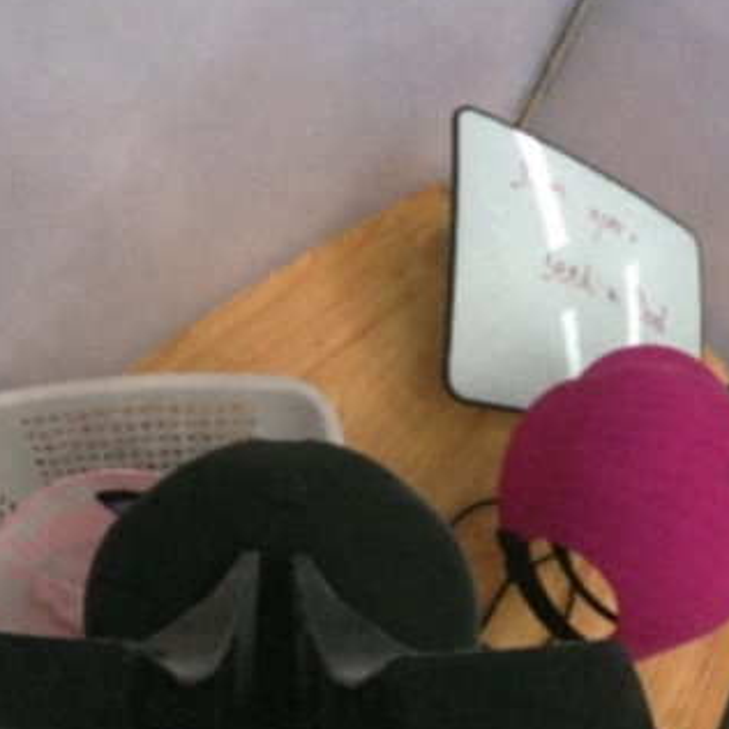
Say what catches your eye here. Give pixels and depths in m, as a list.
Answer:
- pink hat (684, 510): 0.193 m

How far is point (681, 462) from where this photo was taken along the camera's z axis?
7.87 inches

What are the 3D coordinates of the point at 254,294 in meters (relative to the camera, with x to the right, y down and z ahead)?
(-0.111, -0.075, 0.527)

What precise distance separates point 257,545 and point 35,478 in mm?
284

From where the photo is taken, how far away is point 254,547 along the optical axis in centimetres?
13.9

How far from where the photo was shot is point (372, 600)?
138 mm

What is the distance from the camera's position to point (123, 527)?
16.0 cm

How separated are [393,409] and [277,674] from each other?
0.373 meters

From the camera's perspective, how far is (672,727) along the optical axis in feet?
1.196

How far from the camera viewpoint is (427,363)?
1.743 ft

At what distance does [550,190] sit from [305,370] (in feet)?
1.044

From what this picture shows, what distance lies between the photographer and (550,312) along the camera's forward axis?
1.610 ft

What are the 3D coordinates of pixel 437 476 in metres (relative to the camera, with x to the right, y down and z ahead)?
(0.066, 0.099, 0.455)

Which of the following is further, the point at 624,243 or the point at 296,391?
the point at 624,243

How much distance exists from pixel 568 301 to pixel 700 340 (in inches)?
10.66

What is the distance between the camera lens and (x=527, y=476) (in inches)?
10.18

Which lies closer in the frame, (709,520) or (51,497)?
(709,520)

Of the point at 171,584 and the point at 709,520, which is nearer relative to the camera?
the point at 171,584
